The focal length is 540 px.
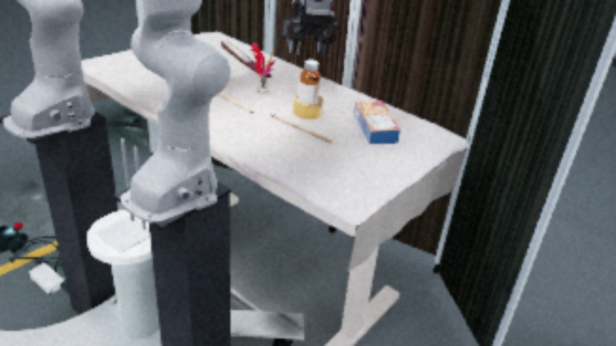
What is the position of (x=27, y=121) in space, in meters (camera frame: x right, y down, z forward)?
(-0.721, -0.133, 1.502)

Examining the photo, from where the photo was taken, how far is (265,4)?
2228 millimetres

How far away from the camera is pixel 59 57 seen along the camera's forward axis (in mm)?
1477

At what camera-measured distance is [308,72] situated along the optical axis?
1661 millimetres

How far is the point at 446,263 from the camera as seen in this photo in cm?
211.5

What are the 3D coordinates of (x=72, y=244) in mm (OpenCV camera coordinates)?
(-726, 223, 1794)

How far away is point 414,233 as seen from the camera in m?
2.288

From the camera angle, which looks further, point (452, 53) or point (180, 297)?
point (452, 53)

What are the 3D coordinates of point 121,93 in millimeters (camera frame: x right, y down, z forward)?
(-574, -247, 1769)

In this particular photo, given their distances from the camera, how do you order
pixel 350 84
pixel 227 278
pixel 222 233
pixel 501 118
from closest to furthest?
pixel 222 233 → pixel 227 278 → pixel 501 118 → pixel 350 84

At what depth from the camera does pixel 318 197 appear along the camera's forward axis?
1.371 meters

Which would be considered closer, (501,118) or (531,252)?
(531,252)

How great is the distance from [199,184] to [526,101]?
0.958m

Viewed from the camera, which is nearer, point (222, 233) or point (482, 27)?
point (222, 233)

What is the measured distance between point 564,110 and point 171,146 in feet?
3.254

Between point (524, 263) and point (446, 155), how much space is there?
40.1 cm

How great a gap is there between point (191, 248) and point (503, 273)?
38.81 inches

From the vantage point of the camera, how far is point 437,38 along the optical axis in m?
1.855

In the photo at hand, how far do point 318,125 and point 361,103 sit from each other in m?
0.171

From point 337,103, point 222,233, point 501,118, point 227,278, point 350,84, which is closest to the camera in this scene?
point 222,233

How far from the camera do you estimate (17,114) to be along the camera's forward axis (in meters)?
1.510

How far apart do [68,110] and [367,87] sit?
1.021m

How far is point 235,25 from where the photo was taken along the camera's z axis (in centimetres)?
231.1
